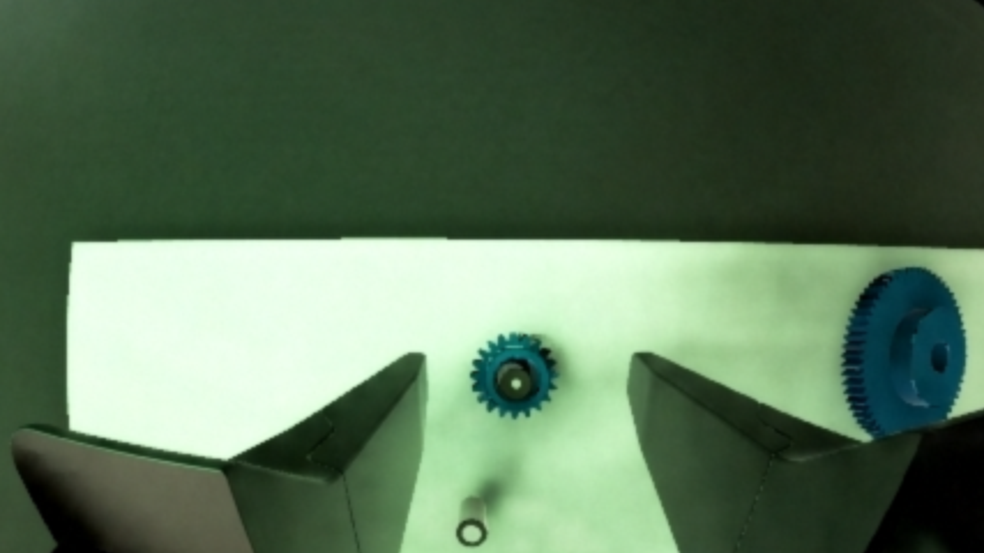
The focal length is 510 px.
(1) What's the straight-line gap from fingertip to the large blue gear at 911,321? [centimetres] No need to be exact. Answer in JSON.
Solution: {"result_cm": 13}
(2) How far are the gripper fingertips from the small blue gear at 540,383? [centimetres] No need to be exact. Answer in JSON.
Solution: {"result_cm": 1}
